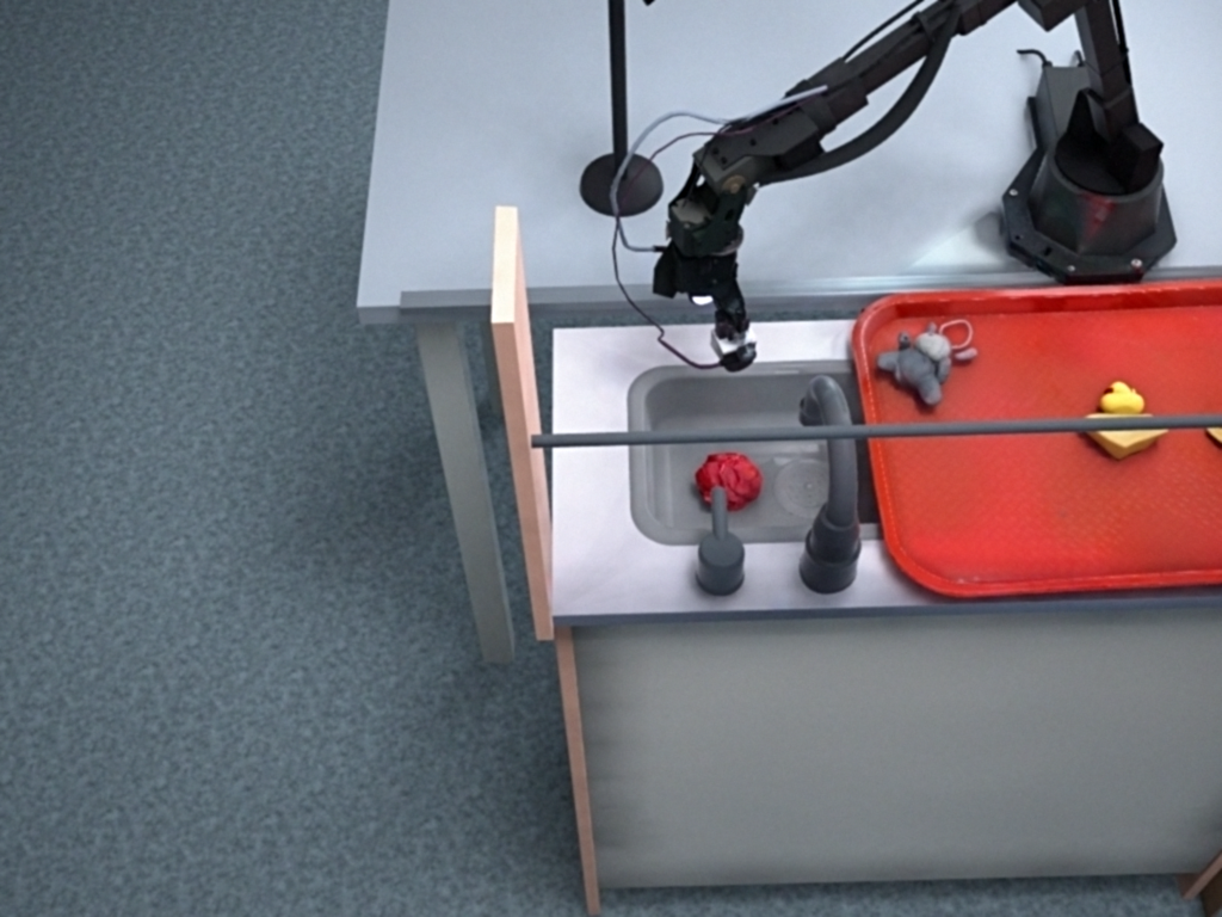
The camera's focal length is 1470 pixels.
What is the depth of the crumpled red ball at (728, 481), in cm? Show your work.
Physical size ≈ 5.7 cm
Edge pixels: (696, 481), (762, 481)
Size in the image = 762 - 696 = 66 px
Distance = focal length × physical size / size in the image = 1470 × 5.7 / 66 = 127.0 cm
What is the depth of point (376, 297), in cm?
131.2
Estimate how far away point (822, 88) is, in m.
1.032
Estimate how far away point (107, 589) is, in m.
2.020
